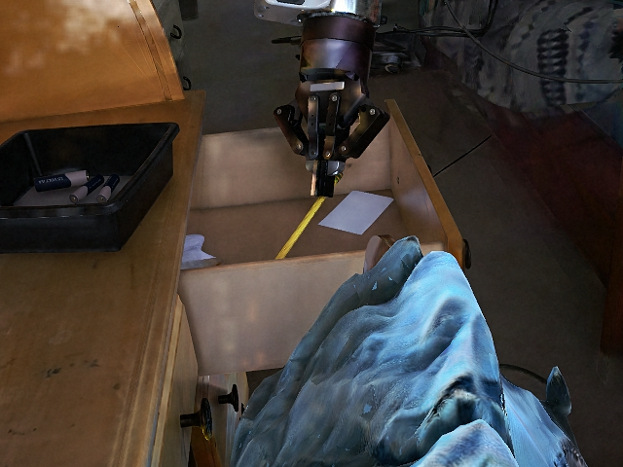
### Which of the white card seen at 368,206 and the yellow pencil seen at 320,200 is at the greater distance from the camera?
the white card

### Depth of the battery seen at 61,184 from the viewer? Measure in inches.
roughly 27.8 inches

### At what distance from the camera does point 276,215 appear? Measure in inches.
roughly 37.7 inches

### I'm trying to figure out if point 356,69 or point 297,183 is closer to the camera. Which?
point 356,69

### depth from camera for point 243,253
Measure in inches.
roughly 34.7 inches

